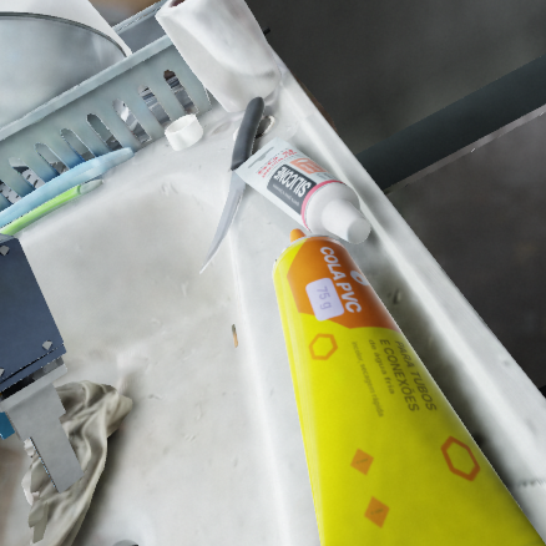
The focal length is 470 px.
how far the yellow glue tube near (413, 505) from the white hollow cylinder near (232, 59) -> 36.6 centimeters
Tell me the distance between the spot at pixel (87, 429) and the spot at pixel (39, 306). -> 15.5 centimeters
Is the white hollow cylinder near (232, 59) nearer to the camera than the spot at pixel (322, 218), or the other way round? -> the spot at pixel (322, 218)
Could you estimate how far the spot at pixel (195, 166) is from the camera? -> 41.2 centimeters
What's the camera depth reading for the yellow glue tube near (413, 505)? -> 12.3 centimeters
